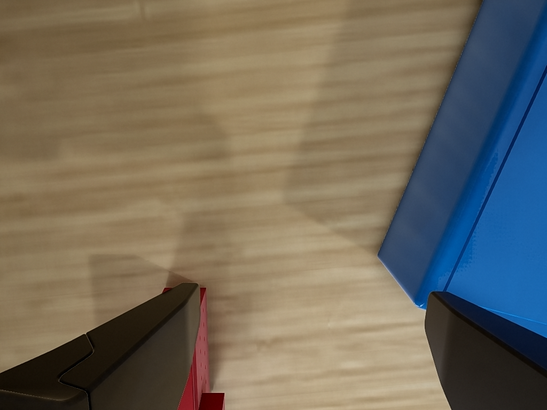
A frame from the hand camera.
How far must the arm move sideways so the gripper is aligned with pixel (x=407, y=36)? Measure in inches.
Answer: 1.3 inches to the right
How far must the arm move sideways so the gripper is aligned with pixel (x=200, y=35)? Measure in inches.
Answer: 1.4 inches to the left
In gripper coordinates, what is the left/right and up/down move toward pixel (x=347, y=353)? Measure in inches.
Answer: 0.7 inches to the right and 2.1 inches down
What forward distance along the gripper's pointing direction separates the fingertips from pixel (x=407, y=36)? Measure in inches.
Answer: 2.5 inches
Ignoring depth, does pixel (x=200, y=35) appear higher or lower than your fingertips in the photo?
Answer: higher
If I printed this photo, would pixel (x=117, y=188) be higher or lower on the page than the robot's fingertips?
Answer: higher
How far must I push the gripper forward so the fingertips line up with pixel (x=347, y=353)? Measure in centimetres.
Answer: 5.9 centimetres
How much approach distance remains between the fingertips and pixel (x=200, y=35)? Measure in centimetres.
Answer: 6.2 centimetres
